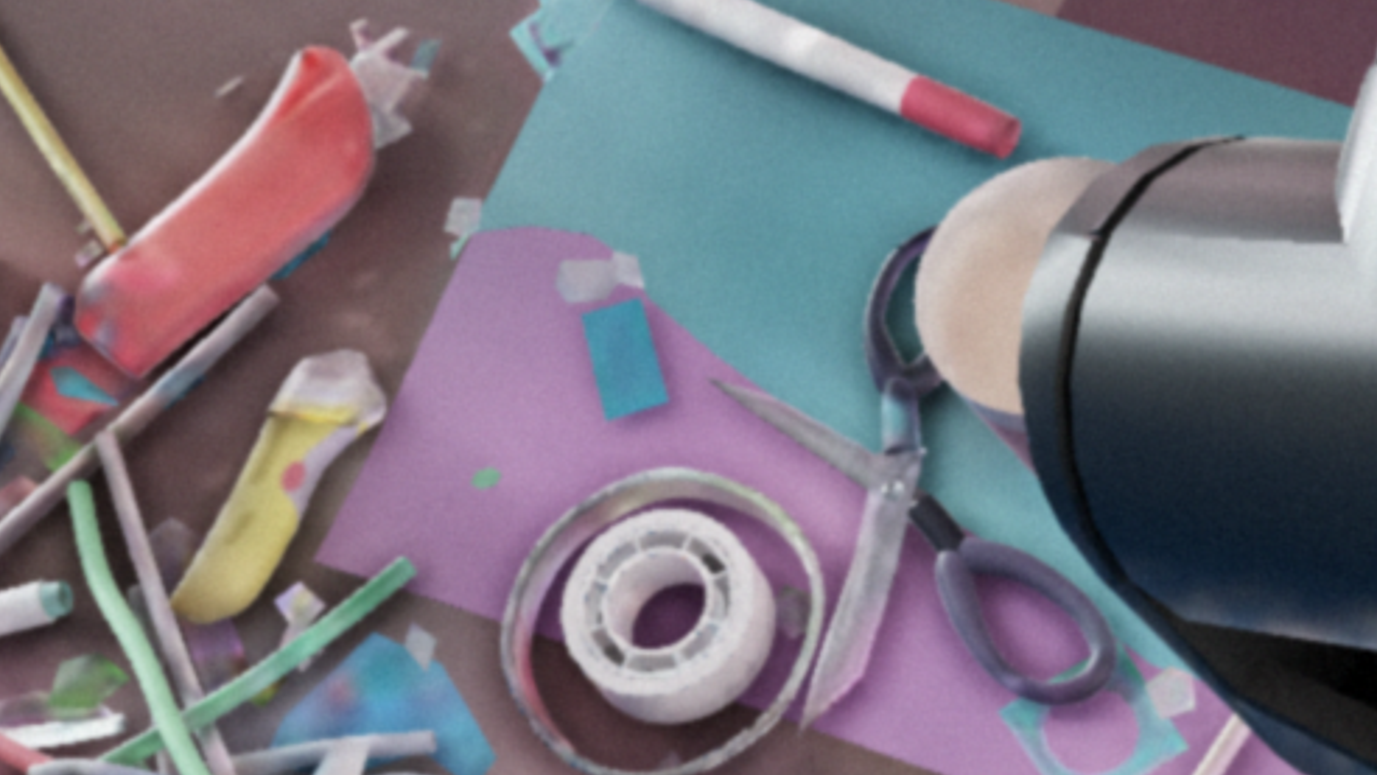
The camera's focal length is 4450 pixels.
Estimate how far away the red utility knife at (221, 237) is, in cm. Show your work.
Physical size ≈ 10.2 cm
Opposite edges: (109, 358), (363, 87)
Size in the image = √((363 − 109)² + (358 − 87)²) = 371 px
Depth = focal length × physical size ÷ size in the image = 4450 × 10.2 ÷ 371 = 122.3 cm
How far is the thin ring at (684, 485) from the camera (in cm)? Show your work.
Physical size ≈ 8.6 cm
Opposite edges: (523, 717), (802, 531)
Size in the image = √((802 − 523)² + (717 − 531)²) = 335 px
Depth = focal length × physical size ÷ size in the image = 4450 × 8.6 ÷ 335 = 114.2 cm
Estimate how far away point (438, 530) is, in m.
1.20
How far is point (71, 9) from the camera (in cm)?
130.2
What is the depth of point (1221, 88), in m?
1.22
